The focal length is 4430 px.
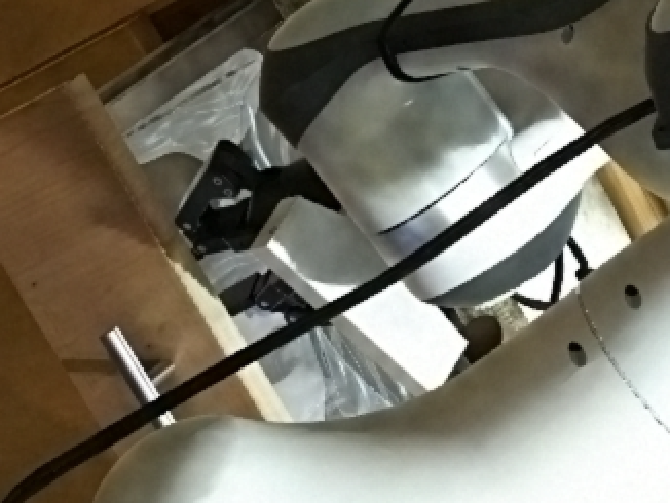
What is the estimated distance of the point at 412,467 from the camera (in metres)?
1.898

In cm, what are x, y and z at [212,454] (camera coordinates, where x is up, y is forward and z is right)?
(-8.7, 190.3, -5.2)

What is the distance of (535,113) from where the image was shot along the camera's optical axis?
2.305 m

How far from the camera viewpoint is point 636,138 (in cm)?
211.3

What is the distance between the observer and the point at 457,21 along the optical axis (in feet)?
7.158

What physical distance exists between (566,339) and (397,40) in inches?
14.33

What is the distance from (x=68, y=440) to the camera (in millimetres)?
2854

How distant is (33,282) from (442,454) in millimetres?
669

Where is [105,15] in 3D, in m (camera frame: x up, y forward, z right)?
(0.143, 2.685, -0.139)

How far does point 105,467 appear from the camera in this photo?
2846mm

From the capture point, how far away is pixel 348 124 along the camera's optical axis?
2265mm

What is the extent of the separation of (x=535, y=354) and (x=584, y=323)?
0.026 meters

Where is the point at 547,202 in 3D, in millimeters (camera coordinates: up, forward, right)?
(26, 2297, 110)

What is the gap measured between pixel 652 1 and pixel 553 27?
0.164 feet

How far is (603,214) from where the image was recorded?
2.670 m

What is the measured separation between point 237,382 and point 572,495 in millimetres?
613

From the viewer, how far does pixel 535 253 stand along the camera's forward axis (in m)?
2.297
